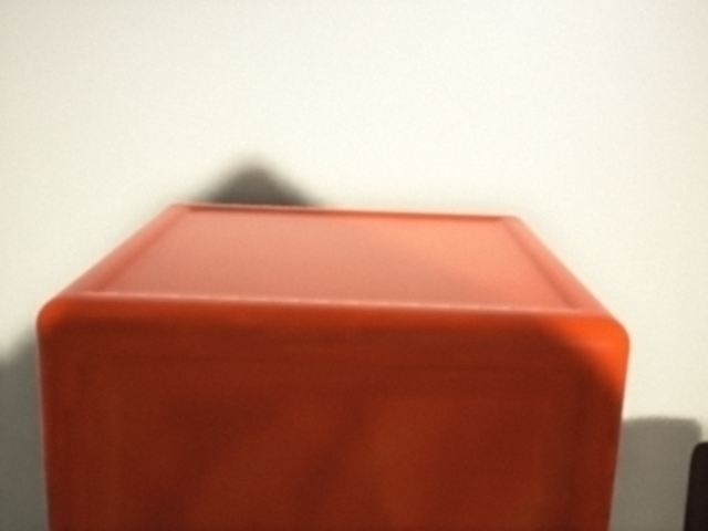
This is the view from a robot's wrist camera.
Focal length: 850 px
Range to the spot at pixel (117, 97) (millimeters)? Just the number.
121

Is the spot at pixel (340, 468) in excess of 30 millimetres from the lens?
yes

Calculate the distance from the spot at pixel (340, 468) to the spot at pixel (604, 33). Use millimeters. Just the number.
74

